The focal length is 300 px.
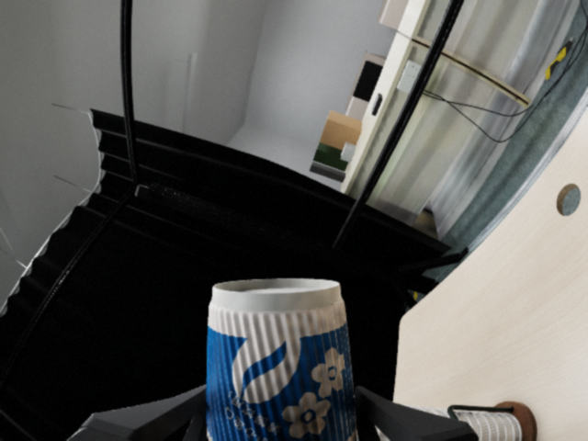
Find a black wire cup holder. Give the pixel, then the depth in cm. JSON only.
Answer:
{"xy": [531, 429], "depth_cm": 21.6}

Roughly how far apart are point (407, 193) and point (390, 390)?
119.4cm

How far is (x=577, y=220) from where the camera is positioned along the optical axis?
27.9cm

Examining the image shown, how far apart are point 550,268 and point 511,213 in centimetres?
15.5

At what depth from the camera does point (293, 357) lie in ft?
0.321

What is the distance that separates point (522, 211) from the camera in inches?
16.13

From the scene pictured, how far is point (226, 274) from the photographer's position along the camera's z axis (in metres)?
1.799

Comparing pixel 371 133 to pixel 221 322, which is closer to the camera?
pixel 221 322

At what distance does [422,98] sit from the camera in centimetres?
135.6

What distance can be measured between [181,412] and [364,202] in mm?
1384

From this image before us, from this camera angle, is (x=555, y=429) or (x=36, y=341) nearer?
(x=555, y=429)

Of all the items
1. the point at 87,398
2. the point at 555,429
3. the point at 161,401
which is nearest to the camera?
the point at 161,401

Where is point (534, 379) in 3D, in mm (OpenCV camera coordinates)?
(314, 208, 263)

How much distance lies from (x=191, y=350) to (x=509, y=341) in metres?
1.498

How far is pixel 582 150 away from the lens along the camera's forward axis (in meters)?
0.286

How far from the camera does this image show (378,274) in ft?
5.553

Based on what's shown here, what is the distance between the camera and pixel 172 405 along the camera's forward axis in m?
0.091

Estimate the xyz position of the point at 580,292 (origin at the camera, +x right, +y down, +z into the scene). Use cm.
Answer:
(35.5, 8.9, 24.3)
